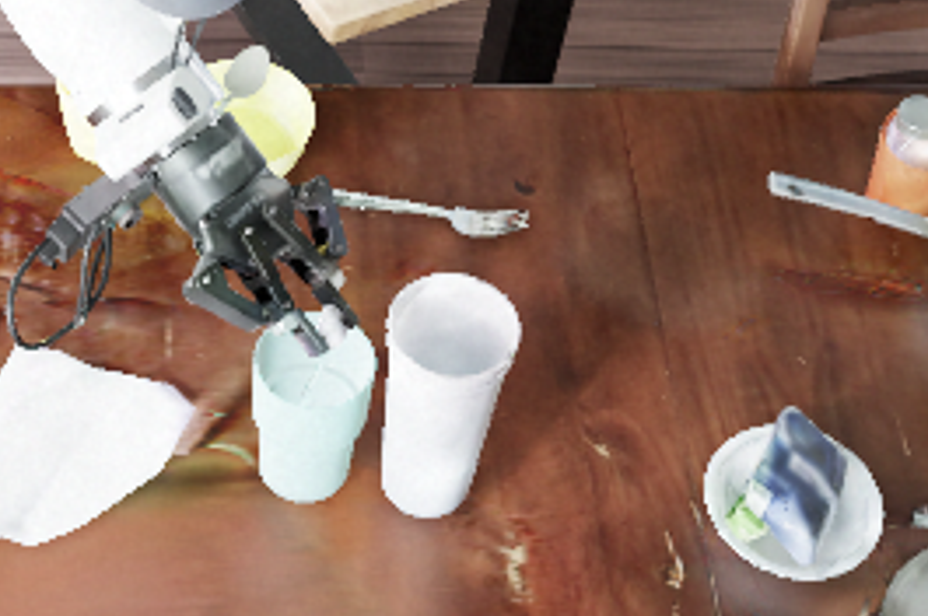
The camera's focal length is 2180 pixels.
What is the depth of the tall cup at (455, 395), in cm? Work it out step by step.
Physical span: about 7.7 cm
Opposite edges: (388, 392), (497, 398)
Span in the image = sqrt((497 - 388)^2 + (398 - 392)^2) = 109 px
Depth = focal length * physical span / span in the image = 2180 * 7.7 / 109 = 154.0 cm
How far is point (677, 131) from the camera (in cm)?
192.3
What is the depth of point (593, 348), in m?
1.761
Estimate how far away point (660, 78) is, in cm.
301.4
